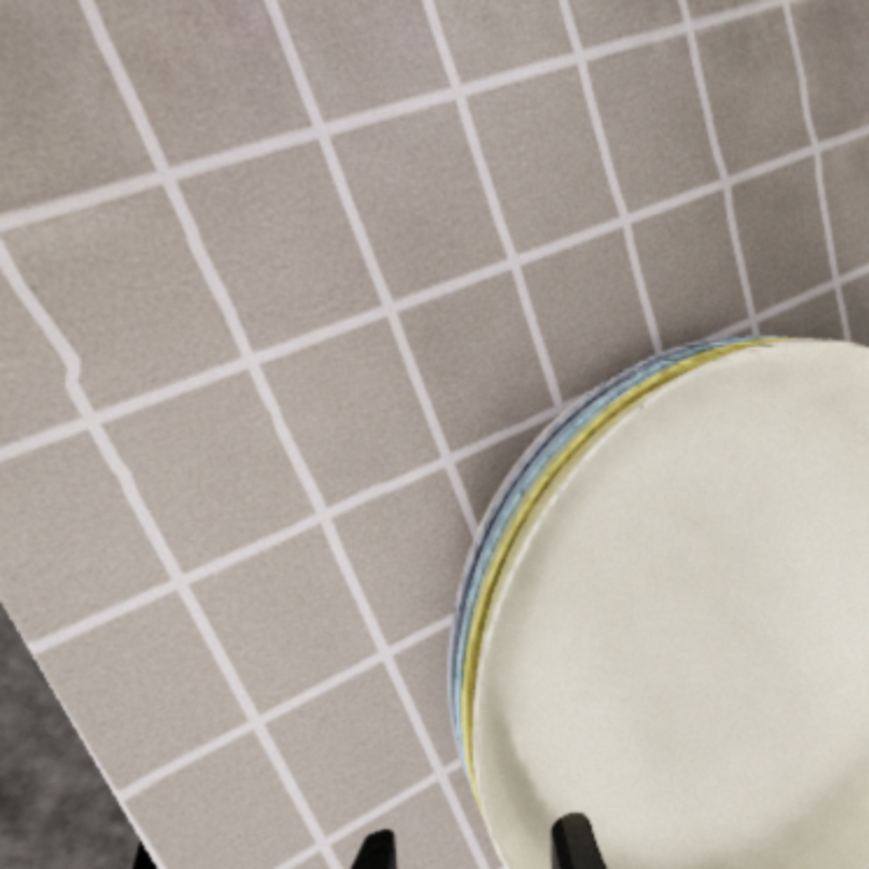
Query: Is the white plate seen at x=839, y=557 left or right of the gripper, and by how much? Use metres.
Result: Right: 0.118 metres.
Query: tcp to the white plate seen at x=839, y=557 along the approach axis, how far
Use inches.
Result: 3.6 inches.
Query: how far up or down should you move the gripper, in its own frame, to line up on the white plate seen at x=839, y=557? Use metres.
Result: Up: 0.017 metres.
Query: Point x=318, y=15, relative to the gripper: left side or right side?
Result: Left.
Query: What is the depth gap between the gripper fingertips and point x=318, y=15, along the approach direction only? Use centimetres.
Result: 7.0 centimetres.
